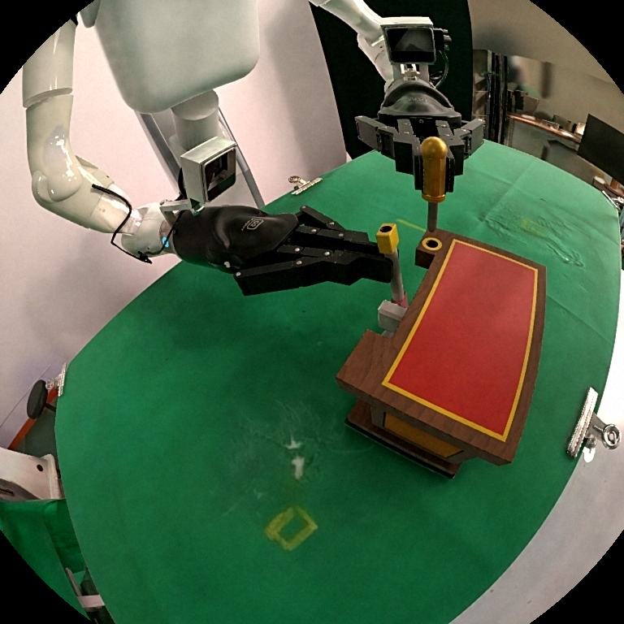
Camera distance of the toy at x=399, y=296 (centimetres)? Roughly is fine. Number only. 20
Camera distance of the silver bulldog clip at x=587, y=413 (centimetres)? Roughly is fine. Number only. 13
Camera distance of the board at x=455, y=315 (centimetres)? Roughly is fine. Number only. 12
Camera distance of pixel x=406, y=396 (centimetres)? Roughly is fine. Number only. 10
